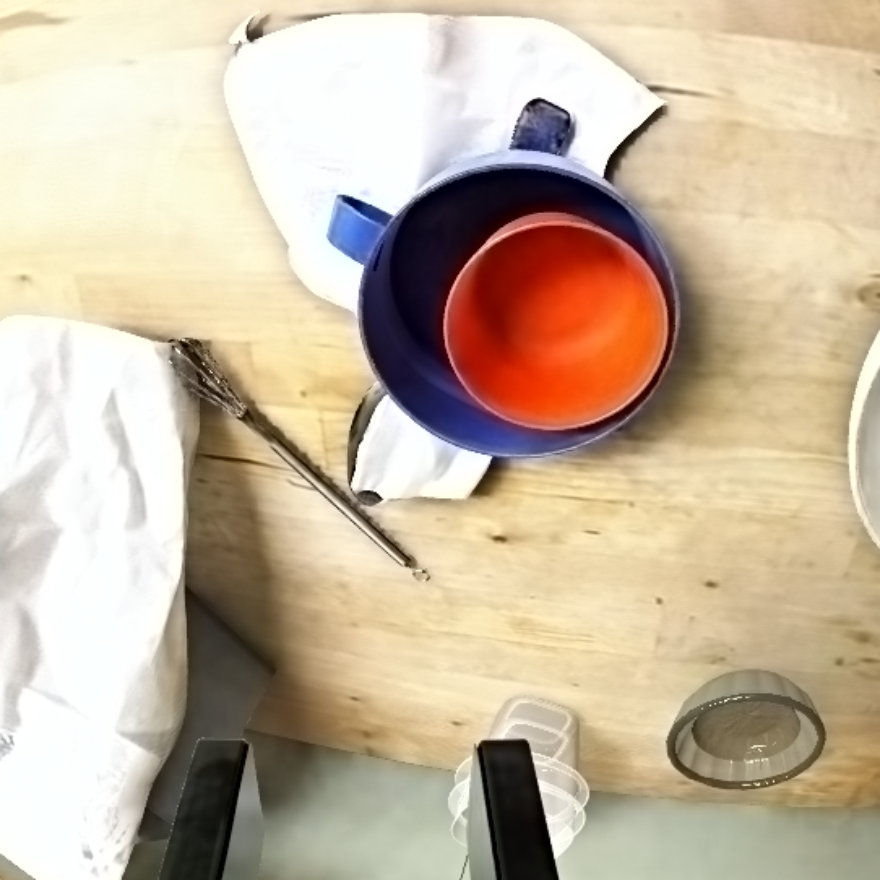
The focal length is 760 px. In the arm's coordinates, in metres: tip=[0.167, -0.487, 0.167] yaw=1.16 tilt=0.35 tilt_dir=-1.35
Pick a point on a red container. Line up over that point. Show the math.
Red container: pixel (538, 351)
Going straight down, the gripper lands at: (541, 275)
Offset right in the image: about 0.001 m
Offset up in the image: about -0.030 m
Image right, in the arm's axes = (cos(yaw), sin(yaw)) = (cos(1.16), sin(1.16)) = (0.399, 0.917)
Image up, in the arm's axes = (-sin(yaw), cos(yaw)) = (-0.917, 0.399)
Move = offset right * image right + offset up * image up = 0.001 * (0.399, 0.917) + (-0.030) * (-0.917, 0.399) = (0.028, -0.011) m
Target = tip + move = (0.167, -0.487) + (0.028, -0.011) = (0.195, -0.498) m
Length of the move = sqrt(0.028^2 + (-0.011)^2) = 0.030 m
Lined up before the move (within 0.02 m)? 0.030 >= 0.02, so no
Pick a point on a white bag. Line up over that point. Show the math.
White bag: pixel (86, 611)
Going straight down, the gripper lands at: (541, 275)
Offset right in the image: about -0.185 m
Offset up in the image: about -0.153 m
Image right, in the arm's axes = (cos(yaw), sin(yaw)) = (cos(1.16), sin(1.16)) = (0.399, 0.917)
Image up, in the arm's axes = (-sin(yaw), cos(yaw)) = (-0.917, 0.399)
Move = offset right * image right + offset up * image up = -0.185 * (0.399, 0.917) + (-0.153) * (-0.917, 0.399) = (0.066, -0.231) m
Target = tip + move = (0.167, -0.487) + (0.066, -0.231) = (0.233, -0.718) m
Length of the move = sqrt(0.066^2 + (-0.231)^2) = 0.240 m
Lined up before the move (within 0.02 m)? 0.240 >= 0.02, so no
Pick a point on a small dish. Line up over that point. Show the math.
Small dish: pixel (773, 739)
Going straight down, the gripper lands at: (541, 275)
Offset right in the image: about 0.166 m
Offset up in the image: about -0.242 m
Image right, in the arm's axes = (cos(yaw), sin(yaw)) = (cos(1.16), sin(1.16)) = (0.399, 0.917)
Image up, in the arm's axes = (-sin(yaw), cos(yaw)) = (-0.917, 0.399)
Move = offset right * image right + offset up * image up = 0.166 * (0.399, 0.917) + (-0.242) * (-0.917, 0.399) = (0.288, 0.056) m
Target = tip + move = (0.167, -0.487) + (0.288, 0.056) = (0.455, -0.431) m
Length of the move = sqrt(0.288^2 + 0.056^2) = 0.293 m
Lined up before the move (within 0.02 m)? 0.293 >= 0.02, so no
